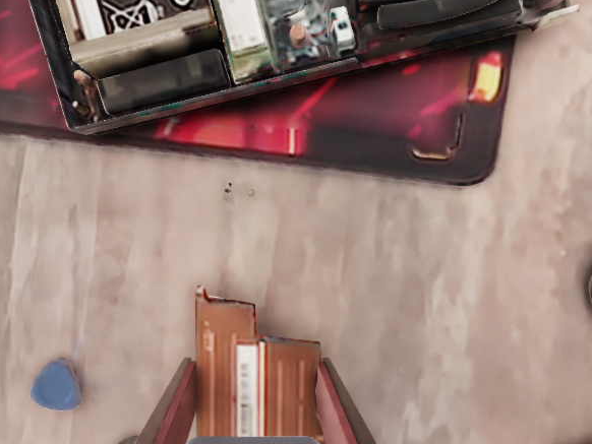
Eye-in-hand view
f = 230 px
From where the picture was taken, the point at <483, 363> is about 158 millimeters away.
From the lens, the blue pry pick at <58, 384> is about 111 millimeters away.
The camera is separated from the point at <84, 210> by 110 millimeters.
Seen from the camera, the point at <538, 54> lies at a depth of 151 millimeters.
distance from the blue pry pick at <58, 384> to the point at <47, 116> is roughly 153 millimeters
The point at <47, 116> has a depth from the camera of 100 millimeters.
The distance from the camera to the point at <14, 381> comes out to 108 millimeters.
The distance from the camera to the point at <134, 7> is 87 millimeters.
